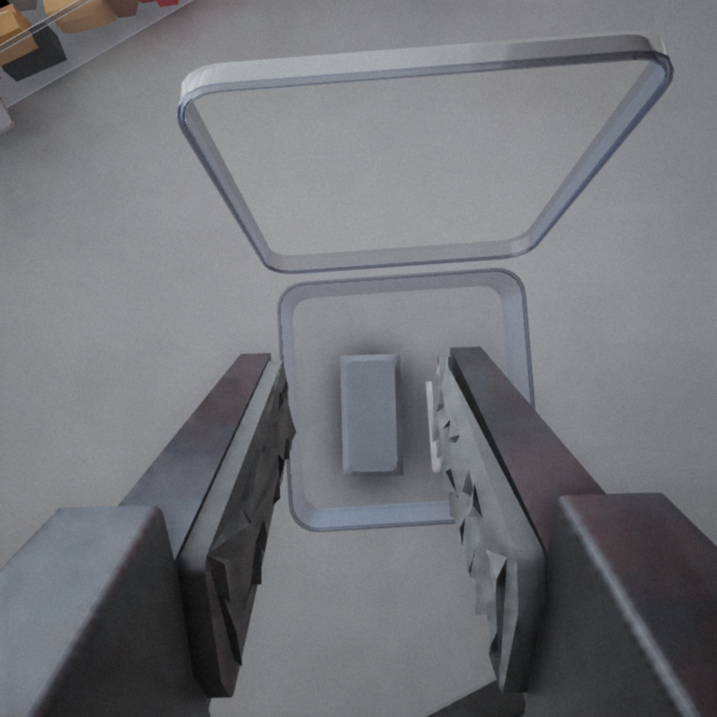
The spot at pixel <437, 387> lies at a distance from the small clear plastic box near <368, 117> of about 0.037 meters.
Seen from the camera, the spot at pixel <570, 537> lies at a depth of 0.030 meters.
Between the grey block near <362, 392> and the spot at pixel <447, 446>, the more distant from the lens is the grey block near <362, 392>.
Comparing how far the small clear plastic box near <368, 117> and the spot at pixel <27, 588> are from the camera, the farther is the small clear plastic box near <368, 117>.
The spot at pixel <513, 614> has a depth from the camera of 0.036 meters.
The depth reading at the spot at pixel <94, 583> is 0.027 meters.
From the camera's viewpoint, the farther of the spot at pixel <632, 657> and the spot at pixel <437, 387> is the spot at pixel <437, 387>.
